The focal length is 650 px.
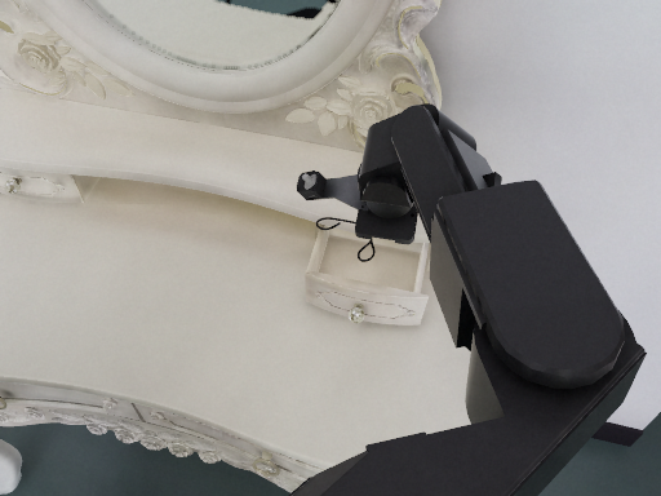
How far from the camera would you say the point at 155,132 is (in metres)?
1.001

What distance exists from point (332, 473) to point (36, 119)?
2.797 ft

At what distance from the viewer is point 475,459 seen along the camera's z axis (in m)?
0.368

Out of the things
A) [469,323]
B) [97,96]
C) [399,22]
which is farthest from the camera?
[97,96]

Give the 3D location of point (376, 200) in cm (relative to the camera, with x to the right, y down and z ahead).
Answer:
(4.7, -4.9, 67.6)

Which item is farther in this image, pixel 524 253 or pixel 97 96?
pixel 97 96

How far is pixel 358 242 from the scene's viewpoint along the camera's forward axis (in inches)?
39.24

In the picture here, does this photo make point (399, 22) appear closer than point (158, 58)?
Yes

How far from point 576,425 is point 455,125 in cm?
31.5

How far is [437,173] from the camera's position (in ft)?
1.793

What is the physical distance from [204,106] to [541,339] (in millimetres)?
700

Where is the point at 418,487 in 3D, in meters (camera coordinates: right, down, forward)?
(0.049, 0.132, 0.360)

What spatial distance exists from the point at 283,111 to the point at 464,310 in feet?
1.867

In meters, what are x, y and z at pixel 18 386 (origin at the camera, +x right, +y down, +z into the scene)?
(-0.445, 0.198, 0.935)

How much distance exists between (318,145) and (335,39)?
201 millimetres

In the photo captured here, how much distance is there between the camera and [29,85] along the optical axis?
3.366ft

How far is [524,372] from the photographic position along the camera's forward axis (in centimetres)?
39.2

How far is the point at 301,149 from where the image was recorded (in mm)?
984

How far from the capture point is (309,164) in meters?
0.963

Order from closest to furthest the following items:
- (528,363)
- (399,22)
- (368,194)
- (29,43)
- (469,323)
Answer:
(528,363), (469,323), (368,194), (399,22), (29,43)

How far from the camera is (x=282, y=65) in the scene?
35.08 inches

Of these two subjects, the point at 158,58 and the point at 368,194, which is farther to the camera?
the point at 158,58

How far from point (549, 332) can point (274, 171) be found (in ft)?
2.024
